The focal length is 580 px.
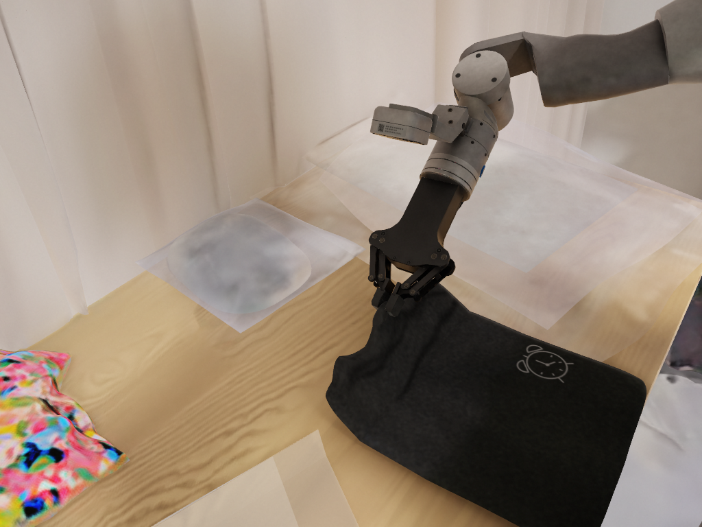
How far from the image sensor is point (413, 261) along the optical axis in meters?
0.563

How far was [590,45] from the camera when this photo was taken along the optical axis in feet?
1.837

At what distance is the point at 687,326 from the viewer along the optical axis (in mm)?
1408

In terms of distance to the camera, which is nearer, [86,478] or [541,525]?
[541,525]

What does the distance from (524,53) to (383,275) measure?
0.952 ft

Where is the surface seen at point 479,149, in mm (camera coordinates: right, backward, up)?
(131, -588, 116)

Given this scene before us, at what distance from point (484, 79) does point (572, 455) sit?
14.44 inches

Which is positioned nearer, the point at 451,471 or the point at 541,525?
the point at 541,525

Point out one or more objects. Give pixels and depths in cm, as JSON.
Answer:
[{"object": "frosted bag", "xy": [246, 259], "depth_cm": 70.7}, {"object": "black folded garment", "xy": [561, 422], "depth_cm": 52.1}]

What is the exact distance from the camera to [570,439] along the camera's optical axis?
0.506 metres

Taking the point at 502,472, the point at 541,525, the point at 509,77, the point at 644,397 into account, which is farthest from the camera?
the point at 509,77

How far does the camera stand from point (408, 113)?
1.572ft

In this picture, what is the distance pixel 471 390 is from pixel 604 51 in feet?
1.147

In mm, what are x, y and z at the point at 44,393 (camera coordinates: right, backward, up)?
(-299, -562, -127)

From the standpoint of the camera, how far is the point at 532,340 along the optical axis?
1.991 ft

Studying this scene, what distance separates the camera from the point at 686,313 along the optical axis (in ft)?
4.645

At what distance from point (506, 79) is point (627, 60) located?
0.366ft

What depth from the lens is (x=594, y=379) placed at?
0.559m
